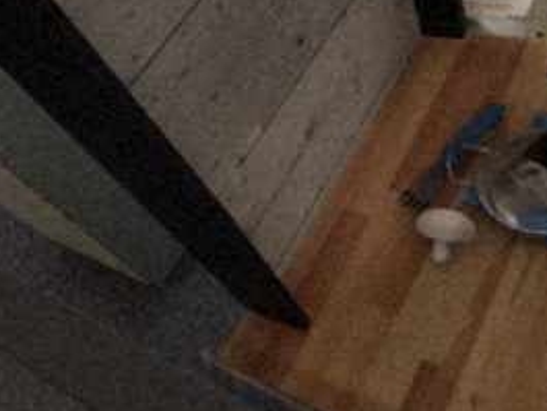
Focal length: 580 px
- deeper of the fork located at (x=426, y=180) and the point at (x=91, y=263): The point at (x=91, y=263)
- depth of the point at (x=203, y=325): 116.8 cm
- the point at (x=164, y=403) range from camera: 17.4 cm
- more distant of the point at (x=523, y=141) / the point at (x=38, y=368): The point at (x=523, y=141)
